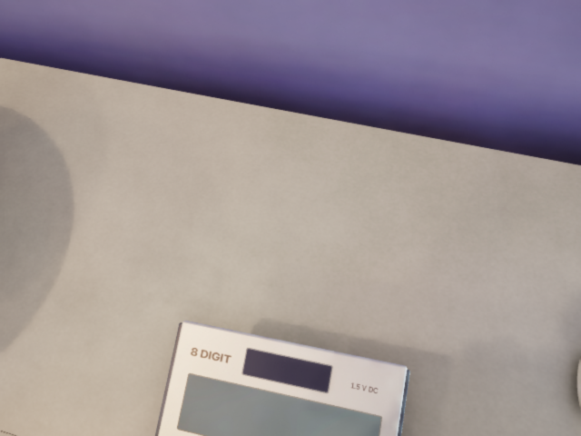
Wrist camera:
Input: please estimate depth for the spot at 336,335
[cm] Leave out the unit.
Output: 25.7
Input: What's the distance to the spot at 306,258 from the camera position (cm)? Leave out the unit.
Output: 27.6
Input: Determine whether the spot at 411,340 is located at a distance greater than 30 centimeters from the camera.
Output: No.
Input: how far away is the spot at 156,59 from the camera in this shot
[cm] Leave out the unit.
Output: 33.7
